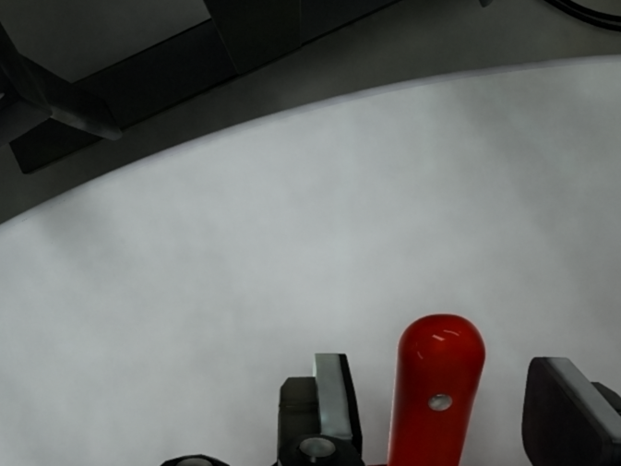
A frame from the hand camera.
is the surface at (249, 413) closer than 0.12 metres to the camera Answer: no
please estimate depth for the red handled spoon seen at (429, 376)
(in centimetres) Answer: 15.8 centimetres
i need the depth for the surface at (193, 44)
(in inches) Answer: 35.5 inches
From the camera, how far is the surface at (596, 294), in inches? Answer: 9.9 inches
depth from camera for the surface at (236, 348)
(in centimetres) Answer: 24.8 centimetres
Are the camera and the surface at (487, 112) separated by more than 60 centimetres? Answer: no
